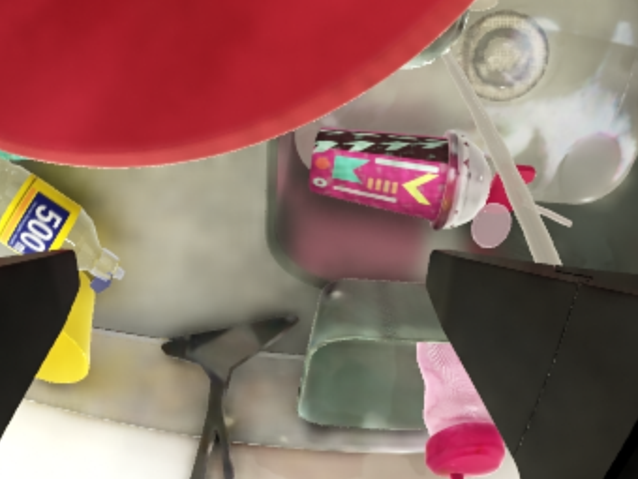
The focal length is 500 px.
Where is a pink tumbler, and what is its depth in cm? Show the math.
Pixel: (398, 169)
Endpoints: (311, 161), (446, 180)
Span in the image = √((446 - 311)² + (180 - 161)²) = 136 px
True span ≈ 11.6 cm
Distance from the camera = focal length · true span / span in the image = 500 · 11.6 / 136 = 42.6 cm
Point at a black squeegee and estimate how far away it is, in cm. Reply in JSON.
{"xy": [244, 339], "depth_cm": 43.2}
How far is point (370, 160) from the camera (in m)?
0.41
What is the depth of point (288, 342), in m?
0.46
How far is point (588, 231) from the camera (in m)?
0.44
